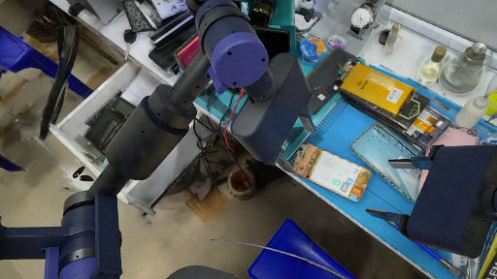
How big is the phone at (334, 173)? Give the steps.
Actual size ~ 14.8 cm
Endpoints: (295, 154), (365, 188)
Size in pixels = sqrt((365 - 295)**2 + (188 - 154)**2) = 78 px
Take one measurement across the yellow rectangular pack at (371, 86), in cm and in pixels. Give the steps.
Actual size ~ 15.3 cm
Endpoints: (337, 73), (409, 101)
Size in pixels = sqrt((409 - 337)**2 + (101 - 73)**2) = 77 px
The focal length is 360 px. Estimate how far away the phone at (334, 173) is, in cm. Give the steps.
Distance from the camera = focal length * actual size / size in pixels = 360 * 14.8 / 78 = 68.3 cm
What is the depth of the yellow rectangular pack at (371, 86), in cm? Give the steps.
Distance from the camera = focal length * actual size / size in pixels = 360 * 15.3 / 77 = 71.5 cm
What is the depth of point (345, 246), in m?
1.324
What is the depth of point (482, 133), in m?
0.688
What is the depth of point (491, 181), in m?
0.476
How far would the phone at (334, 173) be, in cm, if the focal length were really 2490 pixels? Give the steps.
Distance from the camera = focal length * actual size / size in pixels = 2490 * 14.8 / 78 = 472.5 cm
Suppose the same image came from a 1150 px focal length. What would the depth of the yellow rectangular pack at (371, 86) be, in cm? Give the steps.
Distance from the camera = focal length * actual size / size in pixels = 1150 * 15.3 / 77 = 228.5 cm
